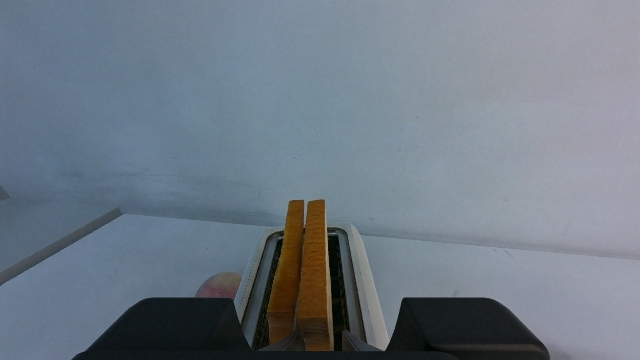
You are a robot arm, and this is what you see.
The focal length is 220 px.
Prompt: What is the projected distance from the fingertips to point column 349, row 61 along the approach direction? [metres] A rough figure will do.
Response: That'd be 0.29 metres.

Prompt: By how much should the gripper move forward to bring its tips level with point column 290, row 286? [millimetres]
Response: Roughly 18 millimetres ahead of the tips.

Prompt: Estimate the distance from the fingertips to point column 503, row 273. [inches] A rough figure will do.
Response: 16 inches from the fingertips.

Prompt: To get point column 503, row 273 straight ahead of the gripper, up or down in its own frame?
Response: Move the gripper down.

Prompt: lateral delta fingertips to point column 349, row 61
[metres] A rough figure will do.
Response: Close to 0.04 metres to the right.

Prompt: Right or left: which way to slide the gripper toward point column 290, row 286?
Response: It's left for point column 290, row 286.

